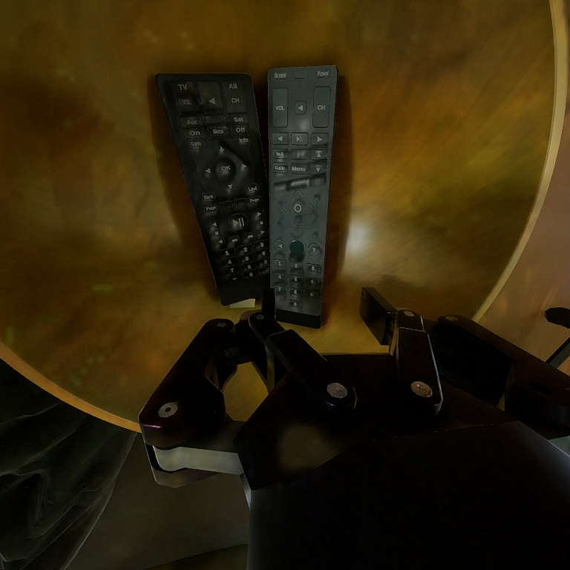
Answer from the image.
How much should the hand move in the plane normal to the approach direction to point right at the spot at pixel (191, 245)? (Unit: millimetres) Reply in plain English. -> To line the gripper up with the spot at pixel (191, 245) in its own frame, it should move 99 millimetres to the left and 25 millimetres up.
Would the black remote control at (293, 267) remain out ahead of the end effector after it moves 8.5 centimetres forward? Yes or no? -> No.
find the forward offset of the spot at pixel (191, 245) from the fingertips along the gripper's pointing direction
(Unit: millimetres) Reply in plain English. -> Projected onto the approach axis, the distance from the fingertips to the spot at pixel (191, 245) comes to 56 millimetres.
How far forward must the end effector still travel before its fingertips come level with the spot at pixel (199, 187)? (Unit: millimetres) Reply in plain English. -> The remaining forward travel before the fingers are even with the spot at pixel (199, 187) is 26 millimetres.
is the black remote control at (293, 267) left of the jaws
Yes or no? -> Yes.
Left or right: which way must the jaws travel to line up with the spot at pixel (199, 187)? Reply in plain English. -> Horizontally, the spot at pixel (199, 187) is offset from the gripper to the left.
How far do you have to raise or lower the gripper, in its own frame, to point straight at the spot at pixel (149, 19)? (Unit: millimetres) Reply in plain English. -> The up/down move of the end effector in its own frame that lines it up with the spot at pixel (149, 19) is 150 millimetres up.
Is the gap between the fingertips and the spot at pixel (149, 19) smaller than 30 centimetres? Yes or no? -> Yes.
